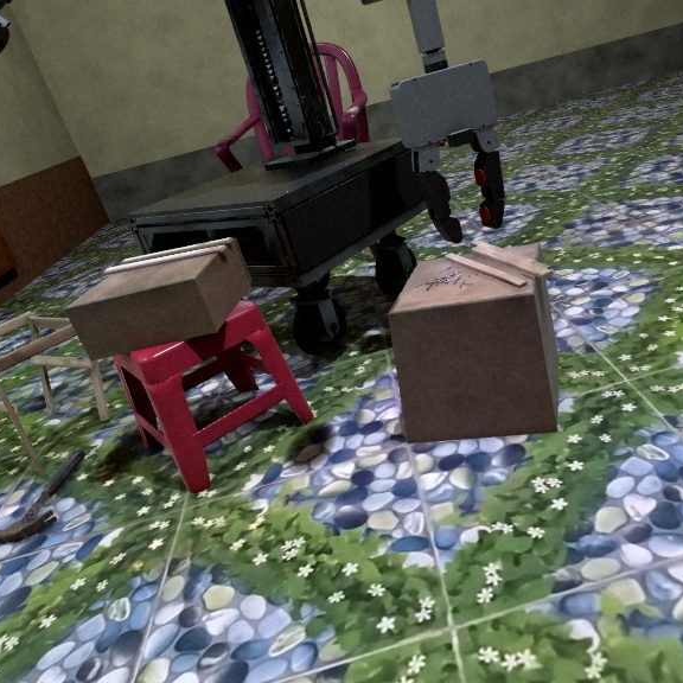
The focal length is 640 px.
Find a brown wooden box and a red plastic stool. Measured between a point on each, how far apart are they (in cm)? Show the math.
Brown wooden box: at (154, 302), depth: about 105.8 cm
Red plastic stool: at (147, 383), depth: about 107.4 cm
Gap in the image plane: about 13.7 cm
Depth gap = 107.4 - 105.8 = 1.6 cm
Total distance = sqrt(gap in the image plane^2 + depth gap^2) = sqrt(13.7^2 + 1.6^2) = 13.8 cm
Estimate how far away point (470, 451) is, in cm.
106.2
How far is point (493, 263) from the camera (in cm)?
110.9
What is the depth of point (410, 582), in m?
0.835
